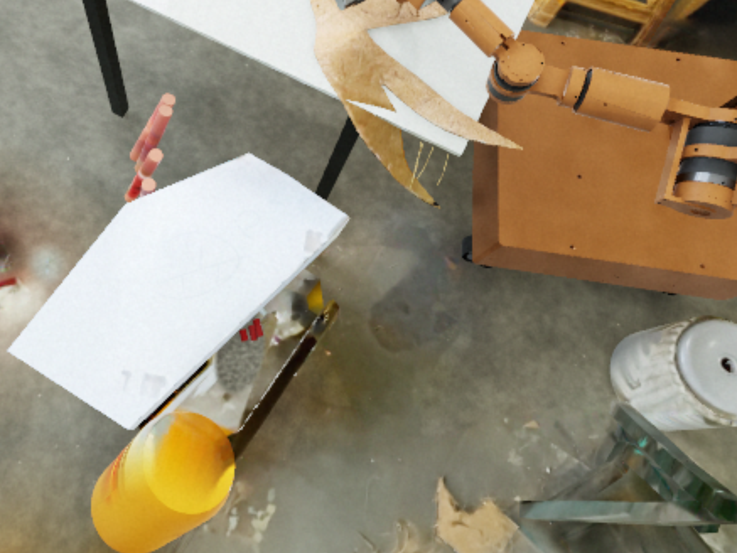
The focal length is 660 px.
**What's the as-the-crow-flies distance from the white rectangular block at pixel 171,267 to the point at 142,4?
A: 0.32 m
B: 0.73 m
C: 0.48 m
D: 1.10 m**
C

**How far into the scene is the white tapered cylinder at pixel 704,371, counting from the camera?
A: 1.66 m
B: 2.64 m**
A

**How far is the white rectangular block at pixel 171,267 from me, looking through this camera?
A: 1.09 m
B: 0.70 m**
A

